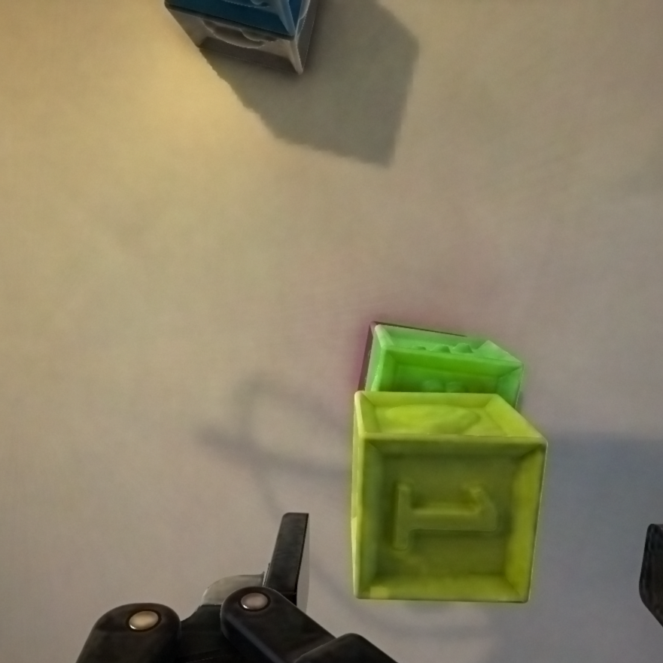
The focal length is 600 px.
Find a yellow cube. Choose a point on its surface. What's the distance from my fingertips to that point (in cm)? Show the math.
Where the fingertips would meet: at (465, 528), depth ≈ 16.7 cm
Yellow cube: at (459, 472), depth ≈ 17.7 cm
Ahead = object depth − fingertip depth = 17.7 − 16.7 = 1.0 cm
Right of the fingertips ≈ 0.0 cm
Down from the fingertips ≈ -1.4 cm
Straight-line distance = √(ahead² + right² + down²) = √(1.0² + 0.0² + (-1.4)²) = 1.7 cm
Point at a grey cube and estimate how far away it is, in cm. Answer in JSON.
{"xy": [287, 59], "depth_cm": 28.9}
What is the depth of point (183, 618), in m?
0.369
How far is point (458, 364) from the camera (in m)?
0.221
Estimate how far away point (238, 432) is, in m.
0.341
